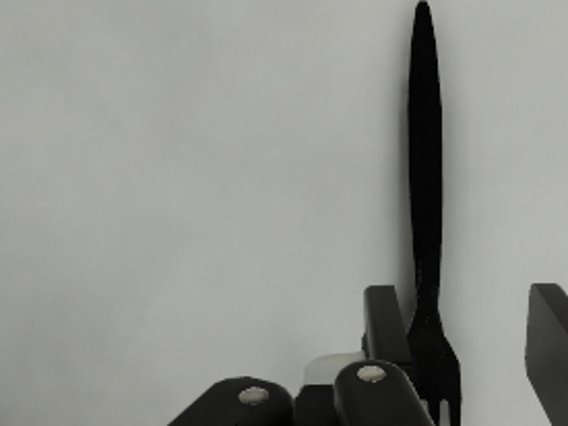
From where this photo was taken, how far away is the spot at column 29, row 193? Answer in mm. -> Approximately 229 mm
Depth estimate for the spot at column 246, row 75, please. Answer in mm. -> Approximately 215 mm
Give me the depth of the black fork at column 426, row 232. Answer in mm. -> Approximately 213 mm
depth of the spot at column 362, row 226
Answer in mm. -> Approximately 226 mm
